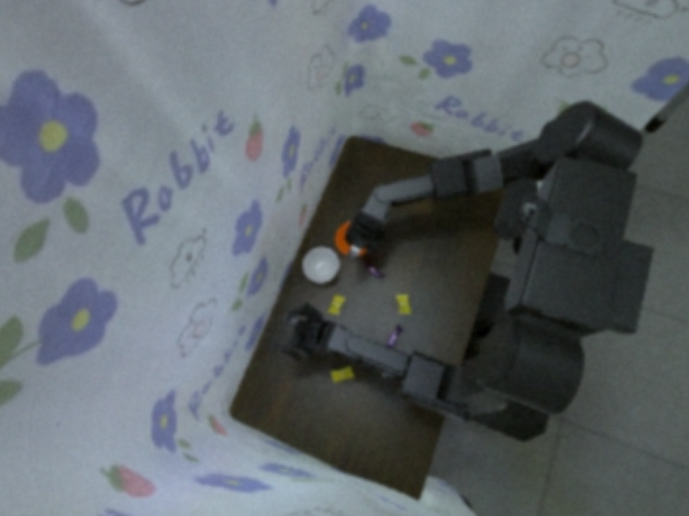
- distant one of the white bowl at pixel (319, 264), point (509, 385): The white bowl at pixel (319, 264).
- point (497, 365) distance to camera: 23.8 inches.
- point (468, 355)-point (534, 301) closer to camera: Point (534, 301).
